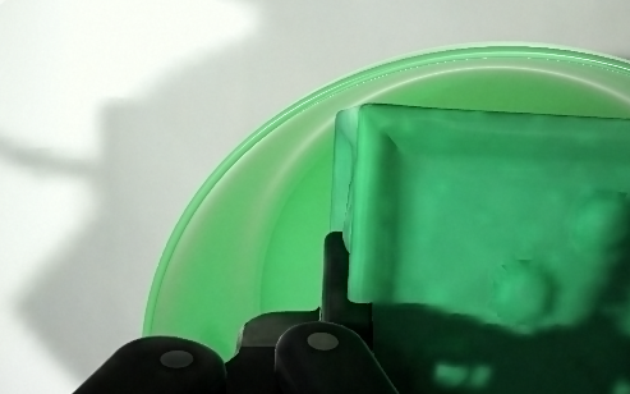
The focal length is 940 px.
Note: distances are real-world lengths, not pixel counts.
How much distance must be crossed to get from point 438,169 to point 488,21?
0.122 metres

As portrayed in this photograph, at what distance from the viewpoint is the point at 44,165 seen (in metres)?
0.283

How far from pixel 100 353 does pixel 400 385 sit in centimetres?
18.3

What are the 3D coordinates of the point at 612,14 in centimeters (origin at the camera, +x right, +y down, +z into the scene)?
(7.8, -4.8, 24.4)

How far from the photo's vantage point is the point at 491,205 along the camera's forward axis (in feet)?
0.459

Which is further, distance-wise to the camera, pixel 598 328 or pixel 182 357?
pixel 598 328

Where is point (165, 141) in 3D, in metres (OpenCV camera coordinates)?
(-0.044, -0.016, 0.275)

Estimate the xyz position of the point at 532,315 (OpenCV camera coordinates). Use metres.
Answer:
(0.032, 0.018, 0.140)

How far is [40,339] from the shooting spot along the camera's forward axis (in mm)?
305

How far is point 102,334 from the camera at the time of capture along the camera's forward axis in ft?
0.987

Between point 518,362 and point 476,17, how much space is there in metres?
0.131

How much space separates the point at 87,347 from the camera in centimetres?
30.3

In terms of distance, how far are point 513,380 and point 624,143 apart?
39mm

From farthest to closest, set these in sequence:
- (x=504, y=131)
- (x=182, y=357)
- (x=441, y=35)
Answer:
(x=441, y=35) → (x=504, y=131) → (x=182, y=357)

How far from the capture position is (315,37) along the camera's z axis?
0.846 feet

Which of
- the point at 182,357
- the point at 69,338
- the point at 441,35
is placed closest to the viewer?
the point at 182,357

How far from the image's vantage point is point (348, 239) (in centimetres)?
15.4

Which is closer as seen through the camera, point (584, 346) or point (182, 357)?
point (182, 357)

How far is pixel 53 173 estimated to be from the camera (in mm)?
284

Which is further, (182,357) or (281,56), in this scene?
(281,56)

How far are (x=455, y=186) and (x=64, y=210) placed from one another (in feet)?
0.583

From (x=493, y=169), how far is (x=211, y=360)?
0.170 feet

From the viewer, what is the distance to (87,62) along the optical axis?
0.886ft
